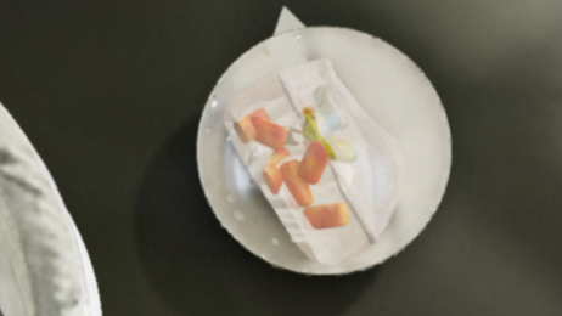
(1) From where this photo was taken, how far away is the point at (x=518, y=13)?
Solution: I'd say 108.8 centimeters.
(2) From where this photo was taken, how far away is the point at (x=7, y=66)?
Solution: I'd say 108.4 centimeters.
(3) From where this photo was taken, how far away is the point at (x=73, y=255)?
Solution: I'd say 78.3 centimeters.
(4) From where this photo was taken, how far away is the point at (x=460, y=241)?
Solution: I'd say 106.4 centimeters.
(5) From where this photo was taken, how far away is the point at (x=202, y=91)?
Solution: I'd say 108.0 centimeters.
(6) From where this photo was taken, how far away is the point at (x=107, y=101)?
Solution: I'd say 108.0 centimeters.
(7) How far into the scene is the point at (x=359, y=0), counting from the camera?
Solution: Roughly 109.0 centimeters.
